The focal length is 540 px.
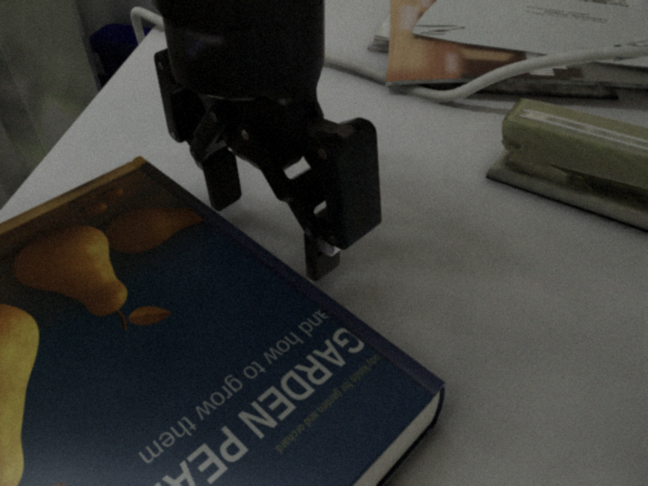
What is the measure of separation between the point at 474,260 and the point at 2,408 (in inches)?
10.40

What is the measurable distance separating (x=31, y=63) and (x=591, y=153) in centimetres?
147.4

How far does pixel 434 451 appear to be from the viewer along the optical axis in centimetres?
25.3

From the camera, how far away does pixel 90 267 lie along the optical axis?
0.28m

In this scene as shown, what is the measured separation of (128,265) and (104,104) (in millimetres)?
252

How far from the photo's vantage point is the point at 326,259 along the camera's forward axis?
30.4 centimetres

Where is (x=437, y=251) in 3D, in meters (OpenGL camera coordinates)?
(0.073, -0.005, -0.347)

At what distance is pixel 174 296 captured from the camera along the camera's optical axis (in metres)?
0.26

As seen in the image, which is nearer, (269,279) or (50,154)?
(269,279)

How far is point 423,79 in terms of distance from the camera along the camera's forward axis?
1.558 ft

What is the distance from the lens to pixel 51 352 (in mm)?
239

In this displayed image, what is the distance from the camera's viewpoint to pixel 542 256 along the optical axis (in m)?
0.34

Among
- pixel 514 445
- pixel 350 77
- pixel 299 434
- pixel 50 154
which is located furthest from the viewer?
pixel 350 77

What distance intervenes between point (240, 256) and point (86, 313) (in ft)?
0.26

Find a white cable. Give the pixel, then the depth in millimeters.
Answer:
[430,94], 475 millimeters

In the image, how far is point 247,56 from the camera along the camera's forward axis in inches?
8.61

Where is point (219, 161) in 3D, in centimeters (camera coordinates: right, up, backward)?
(-6.5, 5.1, -33.6)

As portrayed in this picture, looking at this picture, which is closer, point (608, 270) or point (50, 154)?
point (608, 270)
